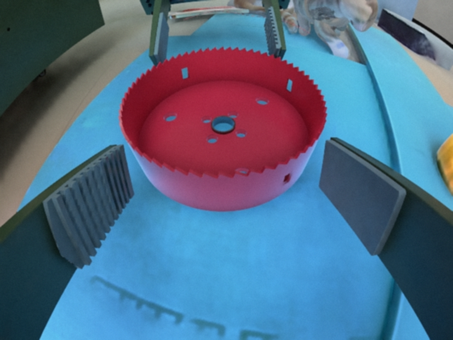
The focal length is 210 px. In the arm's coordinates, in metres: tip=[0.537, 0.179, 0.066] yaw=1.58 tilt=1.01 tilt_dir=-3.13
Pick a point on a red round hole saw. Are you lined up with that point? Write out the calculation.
Red round hole saw: at (211, 81)
Going straight down, the gripper lands at: (225, 194)
Error right in the picture ≈ -0.008 m
Error up in the picture ≈ 0.106 m
Picture right, in the arm's axes = (cos(yaw), sin(yaw)) = (cos(1.58), sin(1.58)) = (-0.009, 1.000)
Picture up, in the arm's axes = (-sin(yaw), cos(yaw)) = (-1.000, -0.009)
Move = error right × picture right + error up × picture up = -0.008 × (-0.009, 1.000) + 0.106 × (-1.000, -0.009) = (-0.106, -0.009) m
Target = tip + move = (0.537, 0.179) + (-0.106, -0.009) = (0.431, 0.170) m
Length of the move = √((-0.106)² + (-0.009)²) = 0.106 m
Lined up (within 0.02 m)? 0.106 ≥ 0.02, so no
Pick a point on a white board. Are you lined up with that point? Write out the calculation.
White board: at (236, 10)
Going straight down, the gripper lands at: (225, 194)
Error right in the picture ≈ 0.037 m
Error up in the picture ≈ 0.428 m
Picture right, in the arm's axes = (cos(yaw), sin(yaw)) = (cos(1.58), sin(1.58)) = (-0.009, 1.000)
Picture up, in the arm's axes = (-sin(yaw), cos(yaw)) = (-1.000, -0.009)
Move = error right × picture right + error up × picture up = 0.037 × (-0.009, 1.000) + 0.428 × (-1.000, -0.009) = (-0.428, 0.033) m
Target = tip + move = (0.537, 0.179) + (-0.428, 0.033) = (0.109, 0.212) m
Length of the move = √((-0.428)² + 0.033²) = 0.429 m
Lined up (within 0.02 m)? 0.429 ≥ 0.02, so no
